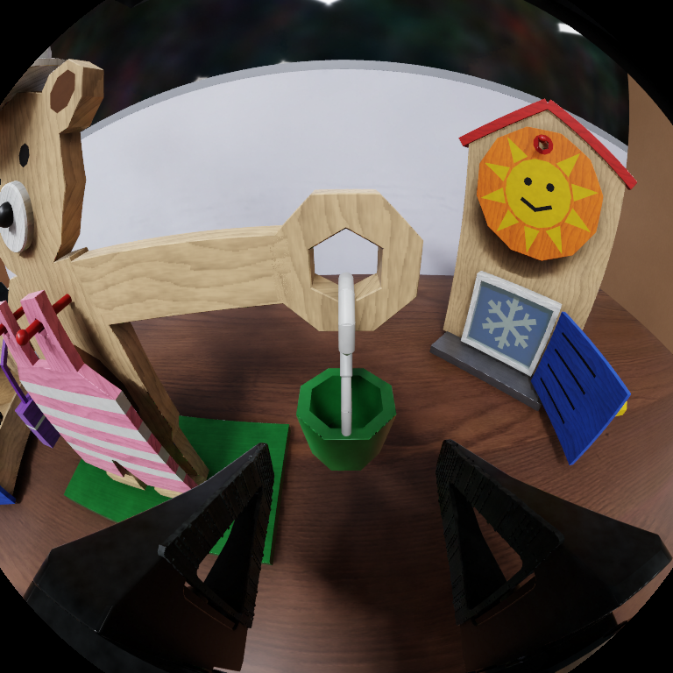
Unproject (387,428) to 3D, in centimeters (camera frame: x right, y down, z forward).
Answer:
(2.2, 3.9, 11.5)

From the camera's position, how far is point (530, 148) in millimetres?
152

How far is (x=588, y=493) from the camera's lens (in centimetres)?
14.4

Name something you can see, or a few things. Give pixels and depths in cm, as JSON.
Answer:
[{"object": "sun", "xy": [527, 197], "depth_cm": 17.5}, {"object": "bucket", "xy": [344, 412], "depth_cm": 10.2}, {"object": "swimsuit", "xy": [80, 390], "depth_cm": 8.7}]

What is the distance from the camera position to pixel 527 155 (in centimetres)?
15.7

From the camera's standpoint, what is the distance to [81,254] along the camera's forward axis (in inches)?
3.16

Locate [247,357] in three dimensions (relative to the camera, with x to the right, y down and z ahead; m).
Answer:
(-0.101, 0.024, 0.309)

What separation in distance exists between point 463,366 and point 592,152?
0.251m

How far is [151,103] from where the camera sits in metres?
0.287

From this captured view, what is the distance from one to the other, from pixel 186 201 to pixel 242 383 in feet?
1.156

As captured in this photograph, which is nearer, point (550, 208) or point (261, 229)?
point (261, 229)

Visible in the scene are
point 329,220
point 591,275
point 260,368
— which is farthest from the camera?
point 260,368

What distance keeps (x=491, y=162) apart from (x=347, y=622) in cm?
35.1

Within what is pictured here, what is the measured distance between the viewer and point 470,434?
8.50 inches

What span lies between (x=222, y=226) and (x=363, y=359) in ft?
1.117

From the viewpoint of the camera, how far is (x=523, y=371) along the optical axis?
252mm

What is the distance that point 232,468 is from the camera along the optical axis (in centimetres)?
6.7

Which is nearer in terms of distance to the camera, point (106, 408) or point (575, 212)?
point (106, 408)
